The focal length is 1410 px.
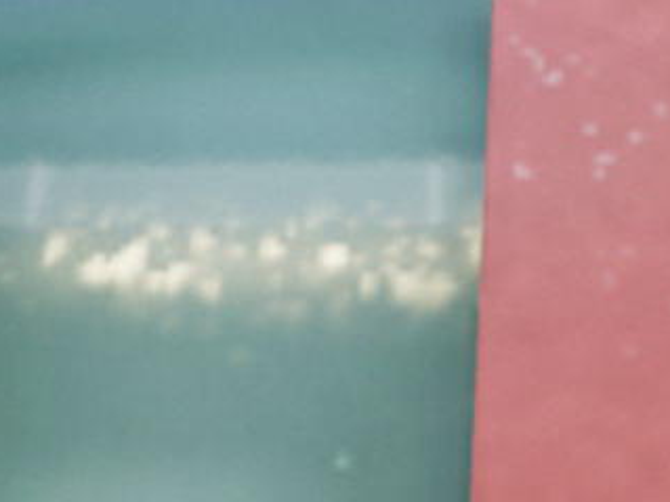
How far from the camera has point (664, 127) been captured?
19.5cm

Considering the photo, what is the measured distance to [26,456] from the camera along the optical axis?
19.6 cm

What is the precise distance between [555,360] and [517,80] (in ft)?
0.144

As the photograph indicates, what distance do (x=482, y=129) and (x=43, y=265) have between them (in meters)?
0.068

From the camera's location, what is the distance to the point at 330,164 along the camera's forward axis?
21.1 centimetres

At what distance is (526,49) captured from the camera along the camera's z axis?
20.4 cm

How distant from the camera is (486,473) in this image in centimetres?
17.5

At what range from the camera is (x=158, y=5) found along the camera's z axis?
0.231 meters

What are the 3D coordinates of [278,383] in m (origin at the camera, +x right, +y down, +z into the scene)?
(-0.008, 0.018, 0.195)

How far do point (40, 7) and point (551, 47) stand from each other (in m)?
0.086

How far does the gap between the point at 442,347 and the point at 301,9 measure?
0.064m

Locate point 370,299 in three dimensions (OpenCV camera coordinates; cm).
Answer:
(0.5, 0.7, 19.9)

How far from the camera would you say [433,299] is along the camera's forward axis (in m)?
0.198

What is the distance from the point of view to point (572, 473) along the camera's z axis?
17.3cm

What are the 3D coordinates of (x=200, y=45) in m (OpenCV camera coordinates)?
(-0.021, -0.033, 0.225)

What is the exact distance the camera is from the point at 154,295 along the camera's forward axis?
20.5cm
